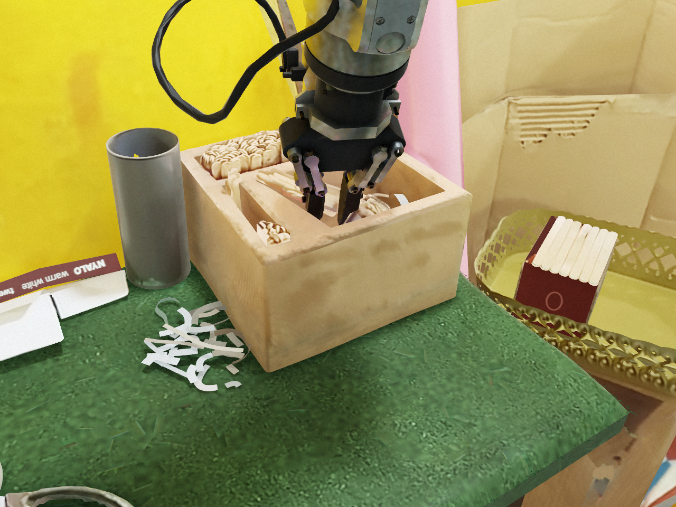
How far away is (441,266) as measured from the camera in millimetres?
582

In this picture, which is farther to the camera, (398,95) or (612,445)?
(612,445)

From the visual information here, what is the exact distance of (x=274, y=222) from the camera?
1.685ft

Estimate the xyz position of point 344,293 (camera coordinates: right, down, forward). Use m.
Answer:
(0.005, 0.032, 0.528)

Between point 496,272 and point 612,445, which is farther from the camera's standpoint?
point 496,272

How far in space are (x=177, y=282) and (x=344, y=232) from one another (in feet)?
0.643

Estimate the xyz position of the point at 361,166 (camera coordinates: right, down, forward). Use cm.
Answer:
(1.8, -6.7, 51.1)

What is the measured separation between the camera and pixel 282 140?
19.06 inches

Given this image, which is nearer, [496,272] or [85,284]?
[85,284]

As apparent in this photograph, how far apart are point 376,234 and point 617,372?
0.991 ft

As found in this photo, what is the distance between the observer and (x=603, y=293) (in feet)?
2.482

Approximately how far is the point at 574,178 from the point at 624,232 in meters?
0.107

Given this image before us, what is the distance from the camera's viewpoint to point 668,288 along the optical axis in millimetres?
756

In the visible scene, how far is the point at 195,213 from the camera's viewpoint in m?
0.592

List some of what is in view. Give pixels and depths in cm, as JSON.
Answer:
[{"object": "grey pipe", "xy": [132, 178], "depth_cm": 54.3}]

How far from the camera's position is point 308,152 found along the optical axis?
48.0 cm

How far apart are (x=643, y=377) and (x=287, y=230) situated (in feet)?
1.236

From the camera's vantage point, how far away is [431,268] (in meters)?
0.575
